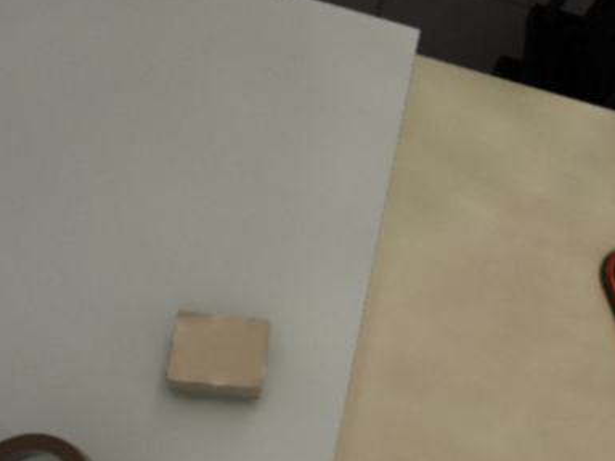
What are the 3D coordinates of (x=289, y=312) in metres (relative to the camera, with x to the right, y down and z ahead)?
(-0.016, 0.080, 0.583)

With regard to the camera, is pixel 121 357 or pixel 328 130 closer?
pixel 121 357

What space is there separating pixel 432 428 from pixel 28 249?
1.379 ft

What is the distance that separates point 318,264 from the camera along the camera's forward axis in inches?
23.98

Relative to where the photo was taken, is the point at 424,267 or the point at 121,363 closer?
the point at 121,363

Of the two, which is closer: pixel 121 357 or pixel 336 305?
pixel 121 357

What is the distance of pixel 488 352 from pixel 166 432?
12.56 inches

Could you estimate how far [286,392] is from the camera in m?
0.550

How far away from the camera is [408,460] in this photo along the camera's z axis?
542 mm

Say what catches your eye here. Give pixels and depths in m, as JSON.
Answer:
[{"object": "small rectangular block", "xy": [215, 363], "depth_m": 0.504}]

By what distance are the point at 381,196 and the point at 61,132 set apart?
1.149 feet

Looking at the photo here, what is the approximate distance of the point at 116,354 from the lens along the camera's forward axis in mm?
548

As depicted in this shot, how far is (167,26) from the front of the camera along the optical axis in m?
0.723

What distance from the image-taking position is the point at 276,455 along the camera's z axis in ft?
1.724

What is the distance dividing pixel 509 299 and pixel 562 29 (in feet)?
3.988

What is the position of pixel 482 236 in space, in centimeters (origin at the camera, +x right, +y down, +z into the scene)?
(19.8, 0.7, 65.4)

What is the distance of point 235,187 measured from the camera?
637mm

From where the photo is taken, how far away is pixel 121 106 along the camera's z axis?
2.179 ft
